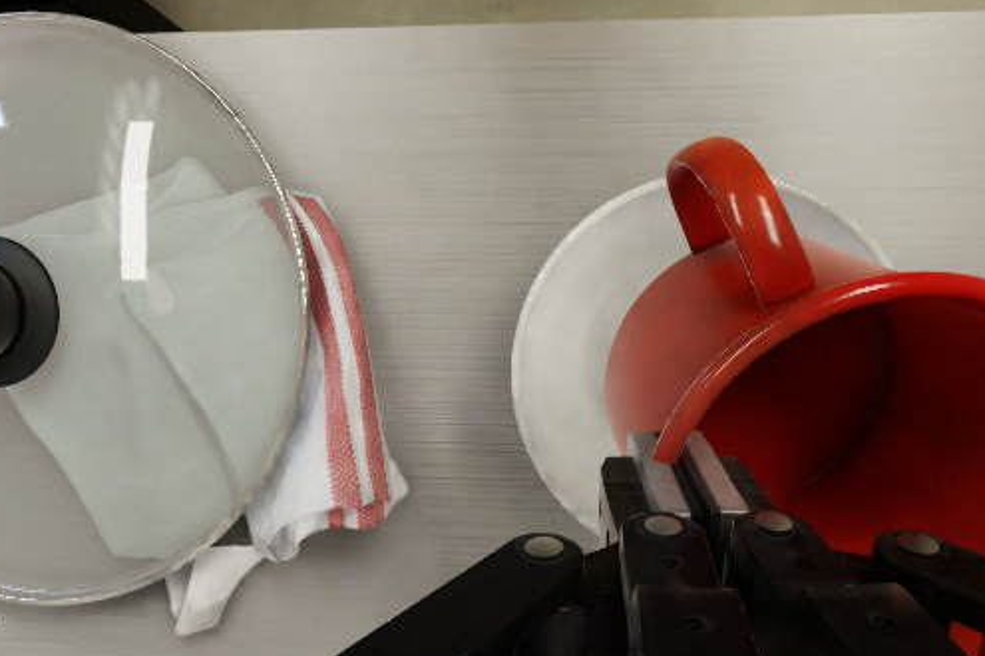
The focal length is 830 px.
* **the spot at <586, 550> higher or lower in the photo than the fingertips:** Lower
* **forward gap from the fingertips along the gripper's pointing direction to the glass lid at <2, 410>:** 152 mm
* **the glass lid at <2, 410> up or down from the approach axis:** Down
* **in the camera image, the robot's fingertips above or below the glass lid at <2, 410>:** Below
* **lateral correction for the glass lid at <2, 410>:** Left
